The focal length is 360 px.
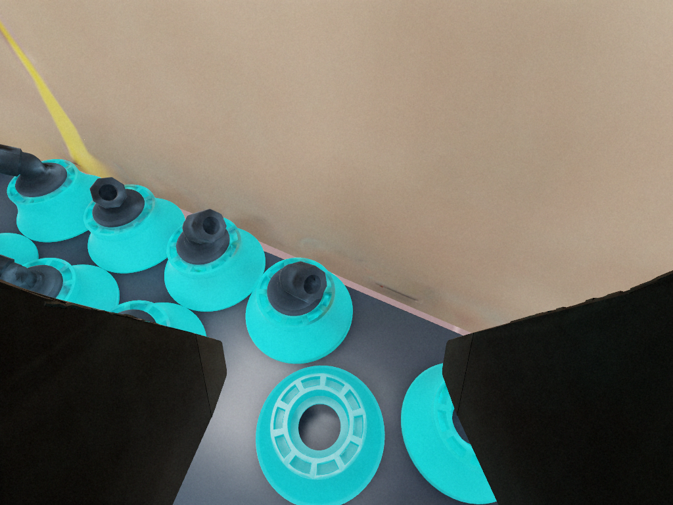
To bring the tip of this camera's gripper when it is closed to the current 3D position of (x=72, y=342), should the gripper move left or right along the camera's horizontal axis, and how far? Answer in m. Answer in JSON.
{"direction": "left", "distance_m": 0.032}

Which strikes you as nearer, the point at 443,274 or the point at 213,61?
the point at 213,61

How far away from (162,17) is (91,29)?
52 millimetres

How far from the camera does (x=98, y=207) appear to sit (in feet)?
0.700

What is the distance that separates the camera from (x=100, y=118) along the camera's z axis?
229 millimetres

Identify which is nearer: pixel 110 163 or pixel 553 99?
pixel 553 99

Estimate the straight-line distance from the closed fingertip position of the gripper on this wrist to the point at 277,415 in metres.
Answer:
0.086

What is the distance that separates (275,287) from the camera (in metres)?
0.185

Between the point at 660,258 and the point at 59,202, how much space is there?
1.033 ft

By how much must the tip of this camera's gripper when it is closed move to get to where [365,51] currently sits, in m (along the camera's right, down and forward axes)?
(0.011, -0.091, 0.026)

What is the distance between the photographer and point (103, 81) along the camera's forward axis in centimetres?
19.9

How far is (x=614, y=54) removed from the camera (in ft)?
0.308

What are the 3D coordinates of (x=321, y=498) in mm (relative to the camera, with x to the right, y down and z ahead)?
(-6, 107, 155)

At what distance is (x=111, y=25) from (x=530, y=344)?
0.689 feet

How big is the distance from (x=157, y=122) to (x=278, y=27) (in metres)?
0.114

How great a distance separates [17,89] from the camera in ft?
0.796

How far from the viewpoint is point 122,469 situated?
0.054 metres

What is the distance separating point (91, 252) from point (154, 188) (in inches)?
2.69

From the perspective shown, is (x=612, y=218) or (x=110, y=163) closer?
(x=612, y=218)

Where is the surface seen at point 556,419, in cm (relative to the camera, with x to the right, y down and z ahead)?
(3.2, 2.4, 5.2)

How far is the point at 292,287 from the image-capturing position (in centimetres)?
16.1

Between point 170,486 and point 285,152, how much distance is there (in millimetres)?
145

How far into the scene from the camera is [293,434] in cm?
16.2

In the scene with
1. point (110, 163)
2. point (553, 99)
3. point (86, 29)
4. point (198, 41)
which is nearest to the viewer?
point (553, 99)

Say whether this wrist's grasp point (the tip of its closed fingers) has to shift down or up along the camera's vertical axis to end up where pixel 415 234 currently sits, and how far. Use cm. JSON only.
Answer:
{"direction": "up", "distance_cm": 3.1}

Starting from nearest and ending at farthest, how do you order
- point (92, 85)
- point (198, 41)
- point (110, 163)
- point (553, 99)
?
point (553, 99) → point (198, 41) → point (92, 85) → point (110, 163)

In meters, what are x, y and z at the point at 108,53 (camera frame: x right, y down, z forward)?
(-0.115, -0.100, 0.180)
